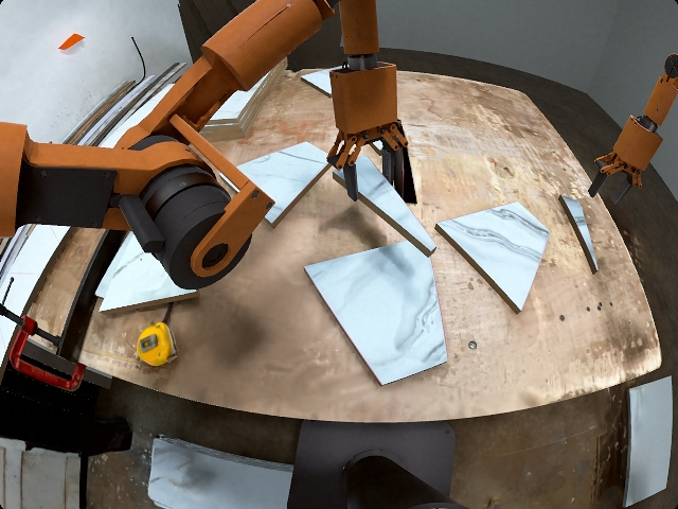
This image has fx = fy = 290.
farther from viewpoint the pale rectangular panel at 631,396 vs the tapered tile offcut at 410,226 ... The pale rectangular panel
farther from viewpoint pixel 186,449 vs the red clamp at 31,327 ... Pixel 186,449
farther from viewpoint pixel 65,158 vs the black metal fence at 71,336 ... The black metal fence at 71,336
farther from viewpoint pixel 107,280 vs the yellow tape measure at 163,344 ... Pixel 107,280
